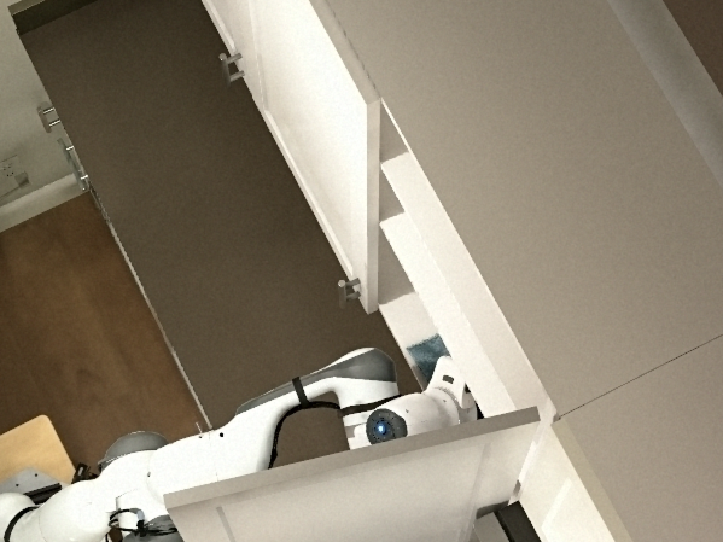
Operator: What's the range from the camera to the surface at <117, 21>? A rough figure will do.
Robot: 3.8 m
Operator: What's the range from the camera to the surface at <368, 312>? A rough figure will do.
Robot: 3.1 m
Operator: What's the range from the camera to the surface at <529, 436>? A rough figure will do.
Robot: 2.2 m
